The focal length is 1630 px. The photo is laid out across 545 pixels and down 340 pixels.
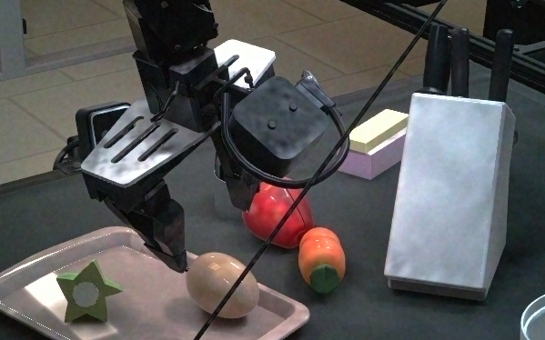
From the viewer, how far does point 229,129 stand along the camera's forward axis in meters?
0.971

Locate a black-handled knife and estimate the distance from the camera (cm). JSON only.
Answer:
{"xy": [498, 86], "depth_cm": 119.0}

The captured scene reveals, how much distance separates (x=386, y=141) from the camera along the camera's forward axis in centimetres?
139.5

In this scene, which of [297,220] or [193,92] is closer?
[193,92]

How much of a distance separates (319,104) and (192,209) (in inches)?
14.37

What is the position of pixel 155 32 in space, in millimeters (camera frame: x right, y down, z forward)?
(-70, -82, 972)

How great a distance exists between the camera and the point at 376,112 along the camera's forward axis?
1.515 meters

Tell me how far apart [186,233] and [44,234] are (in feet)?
0.372

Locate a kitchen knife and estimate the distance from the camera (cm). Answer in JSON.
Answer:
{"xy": [460, 39], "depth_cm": 120.4}

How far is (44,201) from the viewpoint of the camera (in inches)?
53.02

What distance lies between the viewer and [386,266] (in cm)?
118.4

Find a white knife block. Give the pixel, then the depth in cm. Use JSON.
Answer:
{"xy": [461, 151], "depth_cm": 118.3}

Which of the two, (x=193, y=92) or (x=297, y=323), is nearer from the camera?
(x=193, y=92)

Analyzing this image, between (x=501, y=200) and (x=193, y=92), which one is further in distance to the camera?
(x=501, y=200)

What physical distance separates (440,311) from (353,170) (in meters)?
0.238

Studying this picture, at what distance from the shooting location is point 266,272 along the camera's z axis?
4.045ft

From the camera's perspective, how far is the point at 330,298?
119.6 centimetres

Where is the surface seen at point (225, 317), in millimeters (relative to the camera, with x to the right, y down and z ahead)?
(-34, 105, 1155)

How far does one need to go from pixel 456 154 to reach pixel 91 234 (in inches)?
11.51

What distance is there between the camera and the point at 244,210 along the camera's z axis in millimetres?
1123
